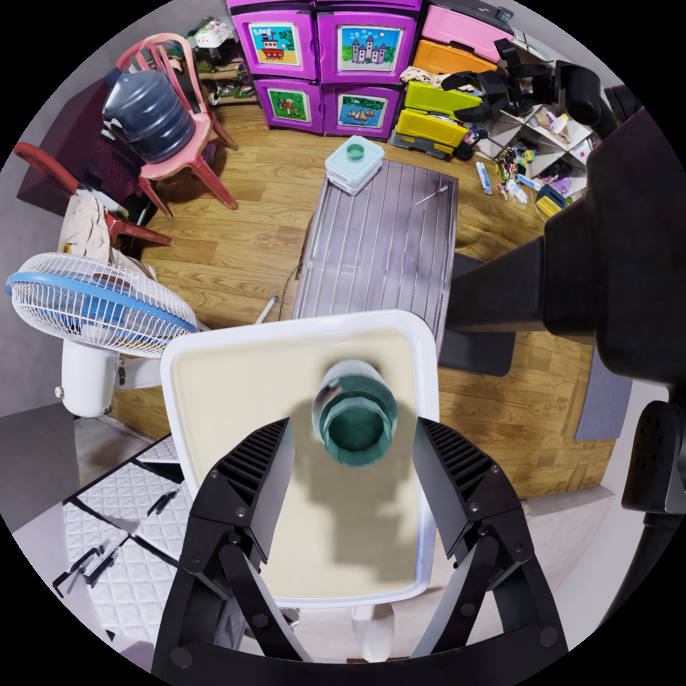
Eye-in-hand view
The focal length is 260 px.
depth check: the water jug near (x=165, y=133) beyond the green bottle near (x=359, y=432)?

Yes.

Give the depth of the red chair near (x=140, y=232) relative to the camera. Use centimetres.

~91.7 cm.

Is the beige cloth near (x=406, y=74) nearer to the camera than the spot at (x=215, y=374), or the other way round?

The spot at (x=215, y=374).

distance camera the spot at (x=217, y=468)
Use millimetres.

~85 mm.

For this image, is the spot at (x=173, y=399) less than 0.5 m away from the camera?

Yes.

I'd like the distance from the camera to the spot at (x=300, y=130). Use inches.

~44.1 in.

